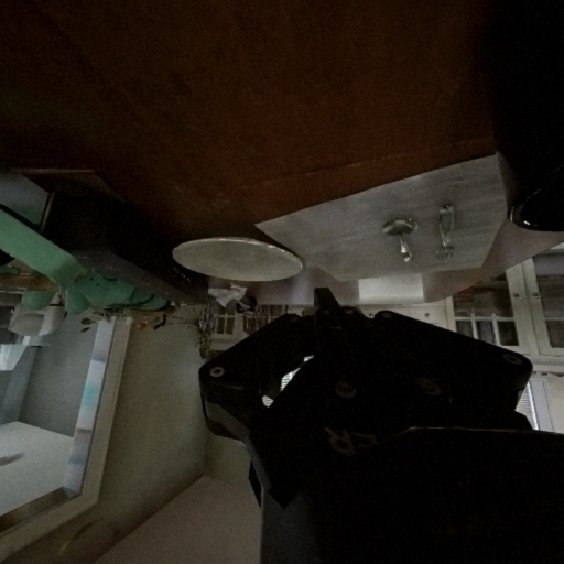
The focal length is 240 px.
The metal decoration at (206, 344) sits 0.78 metres from the camera.
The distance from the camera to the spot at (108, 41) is 0.13 metres.
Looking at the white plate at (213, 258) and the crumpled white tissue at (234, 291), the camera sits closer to the white plate.
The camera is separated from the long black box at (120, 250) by 0.28 metres.
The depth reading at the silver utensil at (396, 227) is 0.31 metres.
